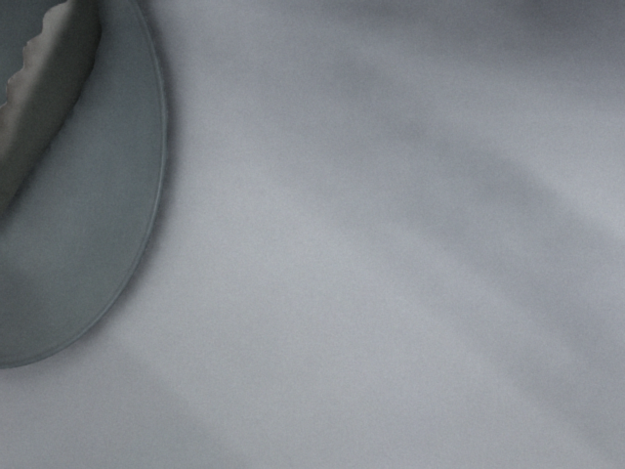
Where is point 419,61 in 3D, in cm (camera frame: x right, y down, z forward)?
(3.7, -6.1, 24.2)

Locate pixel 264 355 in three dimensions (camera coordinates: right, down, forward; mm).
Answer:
(-19, 47, 273)

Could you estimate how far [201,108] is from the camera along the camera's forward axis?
0.903 ft

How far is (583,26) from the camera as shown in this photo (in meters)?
0.222

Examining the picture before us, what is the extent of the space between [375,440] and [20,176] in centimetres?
17.8

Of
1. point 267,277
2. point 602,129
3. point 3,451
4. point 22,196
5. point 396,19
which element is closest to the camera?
point 602,129

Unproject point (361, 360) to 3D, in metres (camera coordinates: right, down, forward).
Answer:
(0.018, 0.047, 0.258)

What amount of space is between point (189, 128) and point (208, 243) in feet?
0.154

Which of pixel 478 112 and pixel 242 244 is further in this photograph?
pixel 242 244

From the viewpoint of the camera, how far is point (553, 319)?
23.2 cm

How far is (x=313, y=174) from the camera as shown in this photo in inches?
10.23

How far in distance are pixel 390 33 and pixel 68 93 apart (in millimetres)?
130

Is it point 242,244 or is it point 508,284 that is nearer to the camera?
point 508,284

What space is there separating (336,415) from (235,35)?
0.151m

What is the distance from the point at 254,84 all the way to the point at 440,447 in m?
0.152

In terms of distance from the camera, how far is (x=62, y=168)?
0.970 ft

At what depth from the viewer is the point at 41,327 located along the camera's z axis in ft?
0.974

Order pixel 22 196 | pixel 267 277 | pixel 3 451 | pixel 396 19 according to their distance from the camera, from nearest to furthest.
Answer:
pixel 396 19 → pixel 267 277 → pixel 22 196 → pixel 3 451

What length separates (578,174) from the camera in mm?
226

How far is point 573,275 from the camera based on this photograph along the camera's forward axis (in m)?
0.229

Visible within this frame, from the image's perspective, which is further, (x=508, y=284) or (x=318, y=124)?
(x=318, y=124)

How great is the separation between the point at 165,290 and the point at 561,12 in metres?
0.182

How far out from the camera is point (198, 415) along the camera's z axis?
28.6 cm
